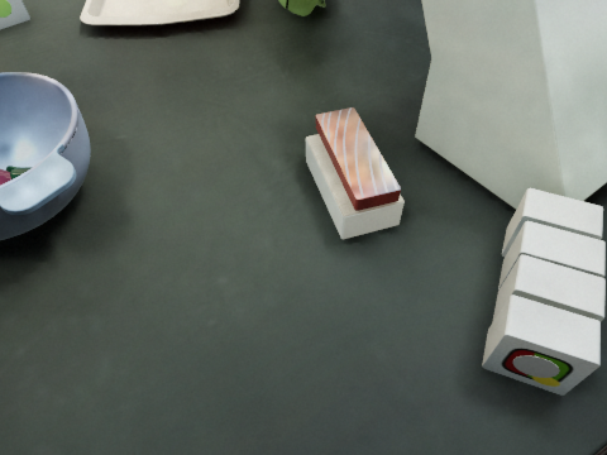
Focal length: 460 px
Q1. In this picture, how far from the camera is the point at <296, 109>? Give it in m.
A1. approx. 0.352m

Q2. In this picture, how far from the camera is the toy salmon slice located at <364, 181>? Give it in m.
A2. approx. 0.256m

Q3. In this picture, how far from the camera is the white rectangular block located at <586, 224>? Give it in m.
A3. approx. 0.232m

